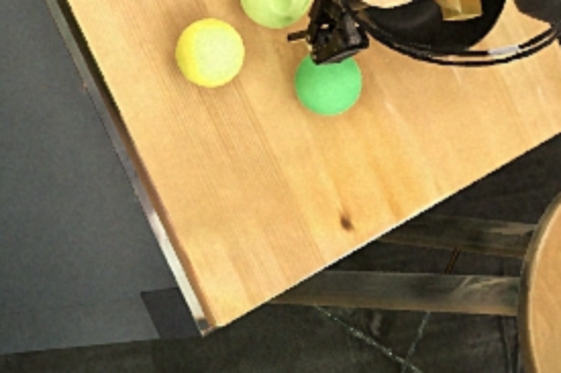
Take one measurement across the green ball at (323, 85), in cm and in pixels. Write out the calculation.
True size ≈ 6.0 cm
Edges: (293, 84), (360, 87)
Size in the image = √((360 - 293)² + (87 - 84)²) = 67 px
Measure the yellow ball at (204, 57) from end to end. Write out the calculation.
True size ≈ 6.0 cm
Edges: (185, 77), (234, 28)
Size in the image = √((234 - 185)² + (77 - 28)²) = 69 px
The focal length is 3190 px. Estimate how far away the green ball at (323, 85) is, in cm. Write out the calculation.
Distance = focal length · true size / size in the image = 3190 · 6.0 / 67 = 285.7 cm
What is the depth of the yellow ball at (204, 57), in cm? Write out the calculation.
Distance = focal length · true size / size in the image = 3190 · 6.0 / 69 = 277.4 cm
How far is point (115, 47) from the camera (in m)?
2.81
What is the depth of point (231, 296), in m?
2.83
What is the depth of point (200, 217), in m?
2.83
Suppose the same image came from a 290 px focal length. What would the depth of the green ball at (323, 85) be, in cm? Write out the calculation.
Distance = focal length · true size / size in the image = 290 · 6.0 / 67 = 26.0 cm
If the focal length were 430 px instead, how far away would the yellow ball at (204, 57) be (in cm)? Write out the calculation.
Distance = focal length · true size / size in the image = 430 · 6.0 / 69 = 37.4 cm
